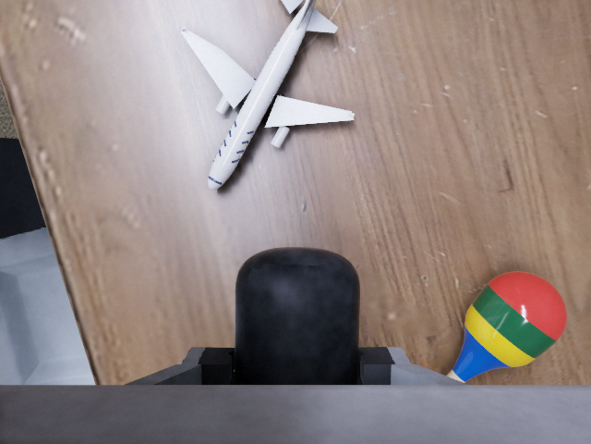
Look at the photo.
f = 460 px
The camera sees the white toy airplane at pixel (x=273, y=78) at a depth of 307 millimeters.
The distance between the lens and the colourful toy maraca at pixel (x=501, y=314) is 306 millimeters.
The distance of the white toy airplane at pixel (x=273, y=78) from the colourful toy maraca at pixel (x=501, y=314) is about 217 millimeters.
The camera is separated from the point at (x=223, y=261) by 348 millimeters.
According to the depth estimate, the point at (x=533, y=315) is 298 millimeters from the camera.
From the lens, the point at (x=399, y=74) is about 332 millimeters away.
